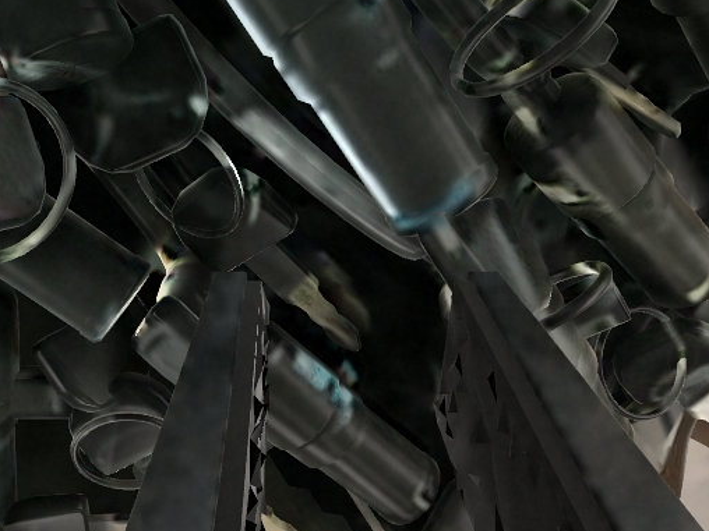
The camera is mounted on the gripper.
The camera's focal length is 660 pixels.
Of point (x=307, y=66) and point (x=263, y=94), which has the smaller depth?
Point (x=307, y=66)

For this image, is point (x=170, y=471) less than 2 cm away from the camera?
No

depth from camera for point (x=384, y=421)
14.8 cm

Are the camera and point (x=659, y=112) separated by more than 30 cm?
No

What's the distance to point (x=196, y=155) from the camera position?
12.7 cm

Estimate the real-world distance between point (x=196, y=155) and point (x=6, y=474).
7.7 cm

